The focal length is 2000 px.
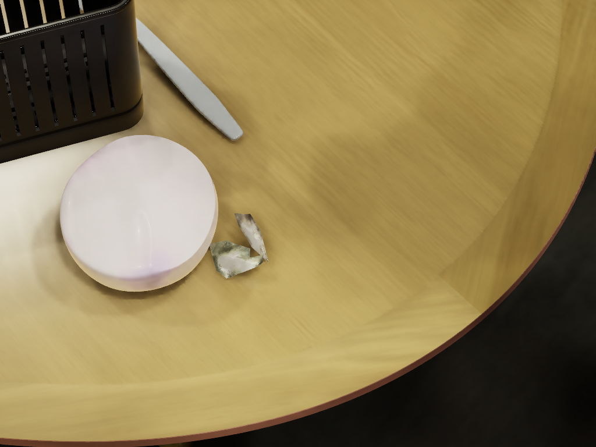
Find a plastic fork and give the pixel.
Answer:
[154, 49]

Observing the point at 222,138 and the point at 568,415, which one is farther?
the point at 568,415

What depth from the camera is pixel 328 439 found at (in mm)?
1570

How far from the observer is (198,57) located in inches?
42.78

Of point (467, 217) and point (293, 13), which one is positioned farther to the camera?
point (293, 13)

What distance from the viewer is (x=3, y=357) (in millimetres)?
991

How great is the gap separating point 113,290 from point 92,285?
0.036ft

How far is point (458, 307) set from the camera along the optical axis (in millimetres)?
1006

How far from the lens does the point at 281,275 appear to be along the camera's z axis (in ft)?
3.33

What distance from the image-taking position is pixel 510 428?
1.58 m

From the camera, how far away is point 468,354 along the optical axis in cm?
160.9

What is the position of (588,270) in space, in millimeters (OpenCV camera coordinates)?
(239, 39, 1649)

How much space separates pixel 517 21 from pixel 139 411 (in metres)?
0.31

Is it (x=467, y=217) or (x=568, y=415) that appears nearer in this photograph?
(x=467, y=217)

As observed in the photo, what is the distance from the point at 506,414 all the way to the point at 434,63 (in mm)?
559

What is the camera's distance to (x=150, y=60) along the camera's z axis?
3.562ft

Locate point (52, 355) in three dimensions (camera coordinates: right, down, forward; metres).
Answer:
(-0.121, 0.066, 0.992)

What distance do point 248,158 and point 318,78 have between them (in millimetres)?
63

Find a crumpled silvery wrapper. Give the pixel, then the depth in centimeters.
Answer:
[227, 254], 101.4 centimeters
